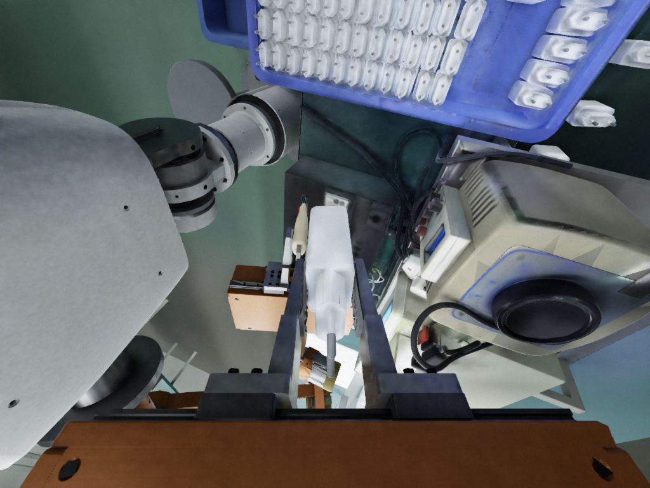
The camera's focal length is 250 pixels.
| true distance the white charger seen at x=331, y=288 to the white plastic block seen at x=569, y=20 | 43.3 cm. |
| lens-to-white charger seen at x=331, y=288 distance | 10.9 cm. |
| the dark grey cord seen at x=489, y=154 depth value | 33.2 cm. |
